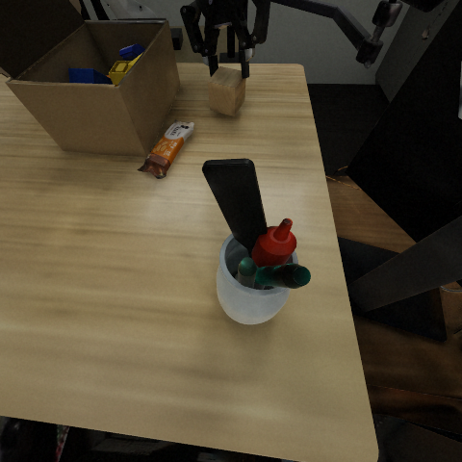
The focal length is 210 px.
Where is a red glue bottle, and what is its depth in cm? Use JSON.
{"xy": [269, 250], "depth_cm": 13.6}
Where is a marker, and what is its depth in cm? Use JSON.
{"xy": [246, 268], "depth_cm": 11.7}
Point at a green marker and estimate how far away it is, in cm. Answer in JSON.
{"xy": [287, 278], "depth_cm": 10.5}
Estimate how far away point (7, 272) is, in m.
0.26
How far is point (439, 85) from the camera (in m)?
0.31
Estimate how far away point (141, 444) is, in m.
0.79
